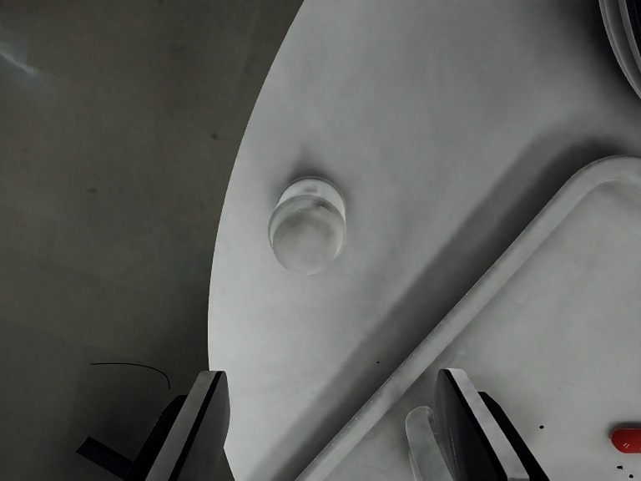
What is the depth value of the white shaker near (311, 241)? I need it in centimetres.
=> 15.0 cm
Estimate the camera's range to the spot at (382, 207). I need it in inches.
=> 8.6 in
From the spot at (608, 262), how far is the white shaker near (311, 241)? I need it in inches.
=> 7.9 in
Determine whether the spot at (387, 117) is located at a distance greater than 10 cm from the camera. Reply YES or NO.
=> YES
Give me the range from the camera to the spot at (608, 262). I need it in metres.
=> 0.220 m
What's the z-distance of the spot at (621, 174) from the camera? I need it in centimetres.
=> 18.0 cm
